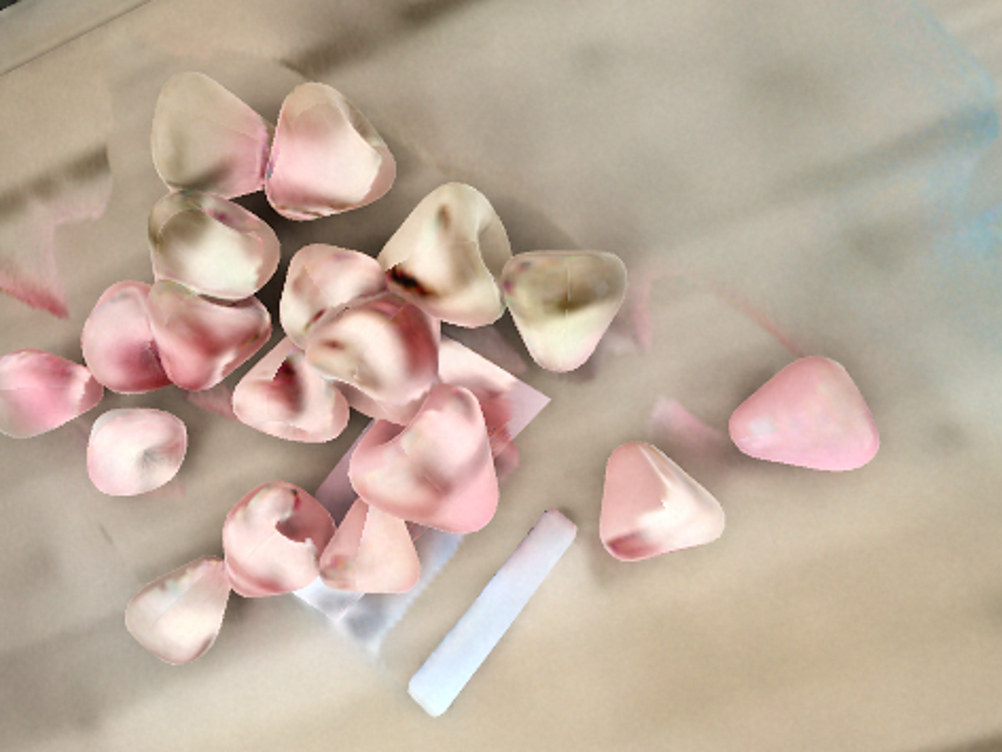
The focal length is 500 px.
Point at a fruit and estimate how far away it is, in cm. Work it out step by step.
Location: (376, 560)
Edges: (332, 536), (416, 581)
Size in pixels = sqrt((416 - 332)^2 + (581 - 536)^2) = 95 px
Actual size: about 2.9 cm
Depth = focal length * actual size / size in pixels = 500 * 2.9 / 95 = 15.3 cm
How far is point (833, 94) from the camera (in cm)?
16.5
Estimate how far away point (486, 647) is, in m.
0.163
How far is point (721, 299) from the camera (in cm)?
16.5
